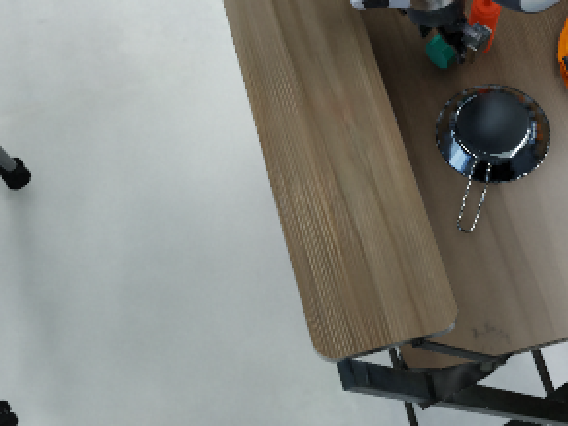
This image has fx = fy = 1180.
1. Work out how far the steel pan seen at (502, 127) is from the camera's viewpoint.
About 1.40 m
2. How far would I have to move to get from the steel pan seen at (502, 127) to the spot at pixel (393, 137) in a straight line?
About 0.18 m
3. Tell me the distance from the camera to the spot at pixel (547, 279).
About 1.34 m
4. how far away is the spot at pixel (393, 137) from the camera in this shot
About 1.29 m
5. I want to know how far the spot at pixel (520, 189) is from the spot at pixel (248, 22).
About 0.37 m
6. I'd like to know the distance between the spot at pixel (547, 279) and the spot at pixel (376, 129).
About 0.26 m
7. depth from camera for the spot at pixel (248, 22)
About 1.37 m
